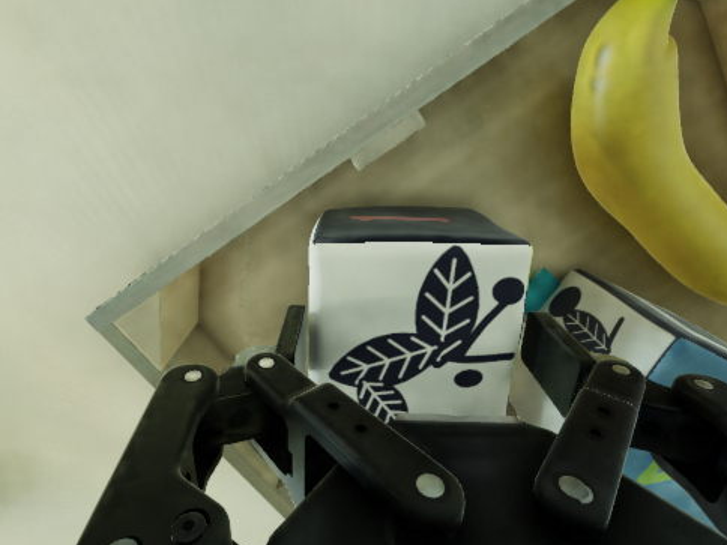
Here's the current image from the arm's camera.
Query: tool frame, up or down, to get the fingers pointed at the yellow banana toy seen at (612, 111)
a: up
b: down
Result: a
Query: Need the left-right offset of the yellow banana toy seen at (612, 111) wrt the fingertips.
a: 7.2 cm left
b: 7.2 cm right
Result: b
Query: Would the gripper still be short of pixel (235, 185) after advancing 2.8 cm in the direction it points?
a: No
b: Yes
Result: b
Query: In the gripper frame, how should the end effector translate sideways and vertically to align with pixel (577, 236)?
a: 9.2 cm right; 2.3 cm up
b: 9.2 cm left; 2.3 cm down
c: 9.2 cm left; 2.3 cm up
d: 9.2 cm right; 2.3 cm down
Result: a
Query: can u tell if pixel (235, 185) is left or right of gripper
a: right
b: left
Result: b
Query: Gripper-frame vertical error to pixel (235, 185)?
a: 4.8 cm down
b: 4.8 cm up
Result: b
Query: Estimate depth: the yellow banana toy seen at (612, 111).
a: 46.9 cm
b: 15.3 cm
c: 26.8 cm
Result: b
